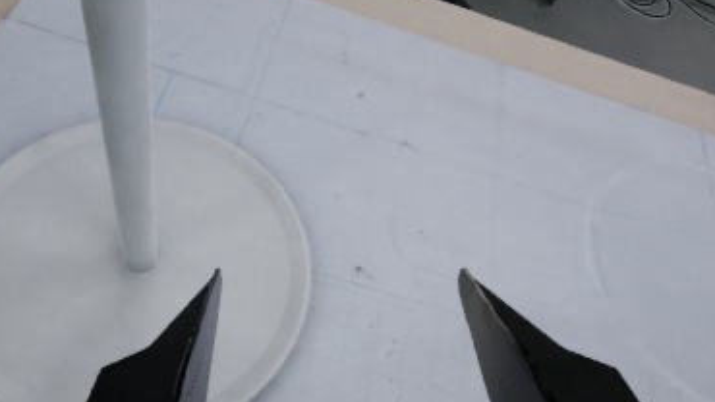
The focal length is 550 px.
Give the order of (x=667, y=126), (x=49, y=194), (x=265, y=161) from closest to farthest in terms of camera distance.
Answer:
(x=49, y=194) → (x=265, y=161) → (x=667, y=126)

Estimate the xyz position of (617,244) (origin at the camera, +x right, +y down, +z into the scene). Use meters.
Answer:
(0.198, 0.035, 0.445)

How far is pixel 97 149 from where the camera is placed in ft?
1.11

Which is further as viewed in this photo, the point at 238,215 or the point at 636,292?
the point at 636,292

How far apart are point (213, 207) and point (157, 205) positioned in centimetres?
3.5

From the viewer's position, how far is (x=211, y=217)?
13.33 inches

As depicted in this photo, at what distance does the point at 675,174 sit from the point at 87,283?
48.1 centimetres

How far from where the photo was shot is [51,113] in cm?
35.3

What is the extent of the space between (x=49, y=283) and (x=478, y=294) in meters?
0.27

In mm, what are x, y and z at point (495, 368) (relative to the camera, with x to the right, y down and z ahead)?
(22, 28, 91)

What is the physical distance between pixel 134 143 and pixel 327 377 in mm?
186

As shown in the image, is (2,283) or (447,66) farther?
(447,66)

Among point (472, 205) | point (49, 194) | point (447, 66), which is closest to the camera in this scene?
point (49, 194)

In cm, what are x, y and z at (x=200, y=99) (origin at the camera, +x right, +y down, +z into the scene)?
(-11.8, -7.5, 39.6)

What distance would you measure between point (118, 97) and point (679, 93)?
1.955ft

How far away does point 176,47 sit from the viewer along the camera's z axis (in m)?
0.41

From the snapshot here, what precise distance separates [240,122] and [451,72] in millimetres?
199

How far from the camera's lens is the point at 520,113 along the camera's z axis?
49.1 centimetres

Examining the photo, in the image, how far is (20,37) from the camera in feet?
1.24

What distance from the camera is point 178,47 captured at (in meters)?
0.42

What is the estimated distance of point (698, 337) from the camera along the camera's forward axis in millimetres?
421

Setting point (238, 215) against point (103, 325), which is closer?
point (103, 325)

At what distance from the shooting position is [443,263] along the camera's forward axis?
387 millimetres
